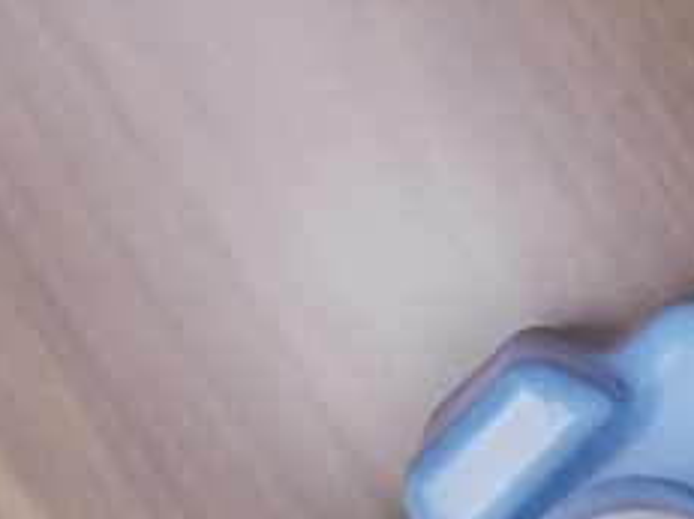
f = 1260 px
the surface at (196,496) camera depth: 20.3cm
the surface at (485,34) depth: 18.7cm
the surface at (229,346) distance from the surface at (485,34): 6.1cm
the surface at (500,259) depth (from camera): 19.0cm
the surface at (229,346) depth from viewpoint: 20.0cm
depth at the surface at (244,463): 20.1cm
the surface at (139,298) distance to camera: 20.2cm
